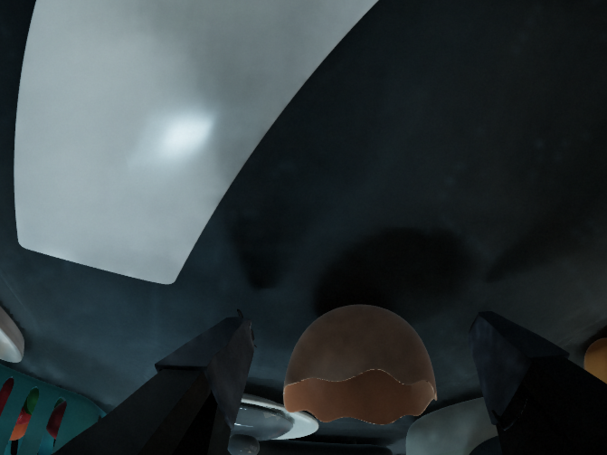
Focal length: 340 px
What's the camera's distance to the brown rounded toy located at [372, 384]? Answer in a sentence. The brown rounded toy located at [372, 384] lies at roughly 4.1 in from the camera.
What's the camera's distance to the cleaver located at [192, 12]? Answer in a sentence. The cleaver located at [192, 12] lies at roughly 1.7 in from the camera.
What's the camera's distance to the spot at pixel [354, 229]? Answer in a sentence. The spot at pixel [354, 229] lies at roughly 3.1 in from the camera.
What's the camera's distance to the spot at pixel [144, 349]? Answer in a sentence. The spot at pixel [144, 349] lies at roughly 5.3 in from the camera.
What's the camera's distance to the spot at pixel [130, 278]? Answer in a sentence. The spot at pixel [130, 278] lies at roughly 3.8 in from the camera.
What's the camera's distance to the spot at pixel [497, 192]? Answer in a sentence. The spot at pixel [497, 192] lies at roughly 2.6 in from the camera.
